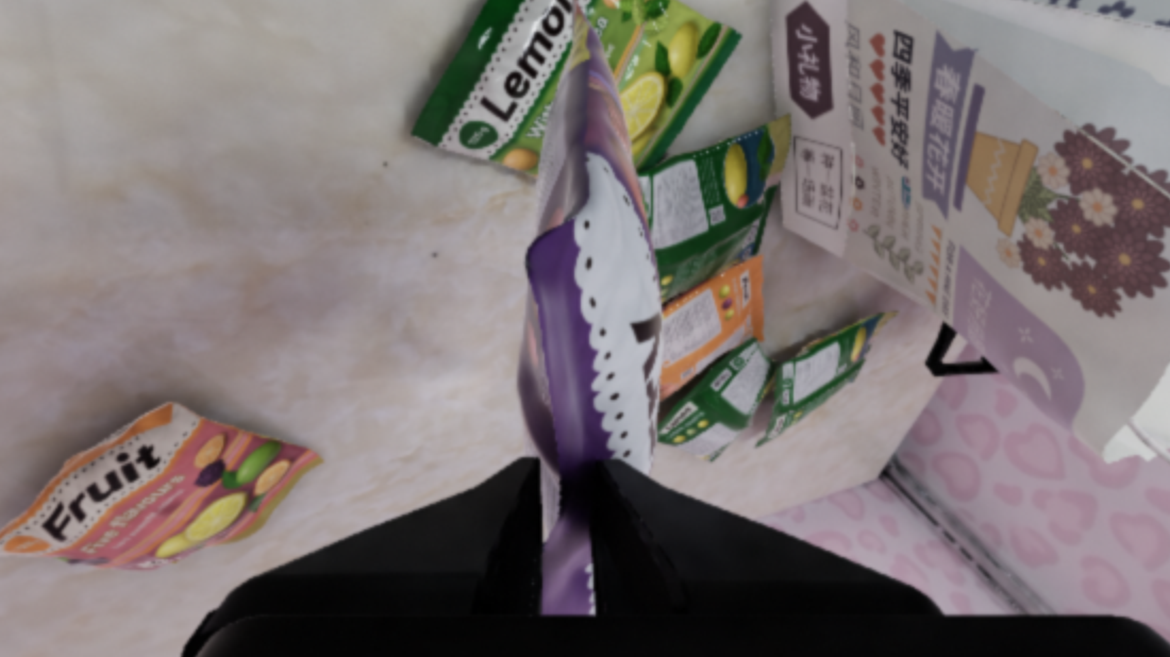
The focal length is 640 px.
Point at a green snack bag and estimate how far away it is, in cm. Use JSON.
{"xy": [803, 379], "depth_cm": 62.2}
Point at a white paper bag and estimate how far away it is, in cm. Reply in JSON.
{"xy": [1058, 173], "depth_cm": 27.0}
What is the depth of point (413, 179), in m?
0.377
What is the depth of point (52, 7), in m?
0.266
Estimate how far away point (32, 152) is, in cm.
29.0
